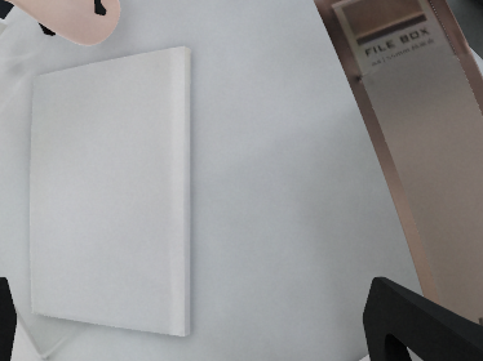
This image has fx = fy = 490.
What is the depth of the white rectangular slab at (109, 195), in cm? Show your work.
Physical size ≈ 29.8 cm
Edge pixels: (109, 326), (110, 59)
Size in pixels = √((110 - 109)² + (326 - 59)²) = 267 px
Depth = focal length × physical size / size in pixels = 490 × 29.8 / 267 = 54.7 cm
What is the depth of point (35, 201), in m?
0.576
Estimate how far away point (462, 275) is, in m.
0.181
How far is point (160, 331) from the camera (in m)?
0.498
